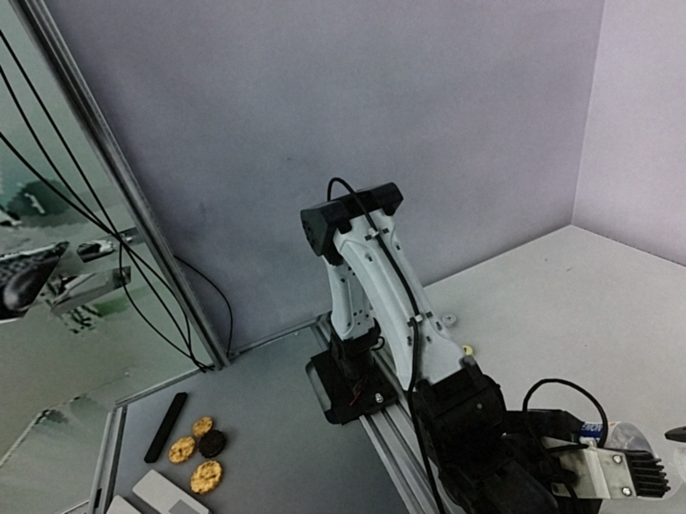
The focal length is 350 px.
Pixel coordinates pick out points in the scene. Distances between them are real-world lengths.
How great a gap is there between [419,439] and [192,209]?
1.805 ft

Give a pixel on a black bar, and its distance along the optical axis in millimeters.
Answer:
(165, 426), 678 millimeters

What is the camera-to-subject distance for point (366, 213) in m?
0.358

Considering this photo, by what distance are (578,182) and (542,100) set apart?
304 millimetres

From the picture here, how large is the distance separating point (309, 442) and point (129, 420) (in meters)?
0.401

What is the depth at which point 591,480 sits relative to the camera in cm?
32.5

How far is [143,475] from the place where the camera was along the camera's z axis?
61.3 cm

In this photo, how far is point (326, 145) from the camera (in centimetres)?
68.4

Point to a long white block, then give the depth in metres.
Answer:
[179,500], 0.547 metres

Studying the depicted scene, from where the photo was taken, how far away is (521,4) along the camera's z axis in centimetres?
71.3

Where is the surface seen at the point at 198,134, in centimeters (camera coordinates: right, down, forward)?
(-25.0, -21.1, 60.2)

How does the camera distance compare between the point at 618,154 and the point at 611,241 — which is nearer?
the point at 618,154

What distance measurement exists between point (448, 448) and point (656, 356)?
0.566 m

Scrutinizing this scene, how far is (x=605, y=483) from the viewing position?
31.7cm

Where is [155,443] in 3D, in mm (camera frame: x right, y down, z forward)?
(-350, 348, 651)

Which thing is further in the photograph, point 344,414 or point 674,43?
point 674,43

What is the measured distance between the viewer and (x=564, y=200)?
101.8 cm

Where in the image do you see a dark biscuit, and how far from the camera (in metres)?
(211, 441), 0.623 metres

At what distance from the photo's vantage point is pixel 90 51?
509 mm

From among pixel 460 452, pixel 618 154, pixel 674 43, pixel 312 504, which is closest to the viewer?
pixel 460 452

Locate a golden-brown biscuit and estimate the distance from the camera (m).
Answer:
(199,481), 0.576 m
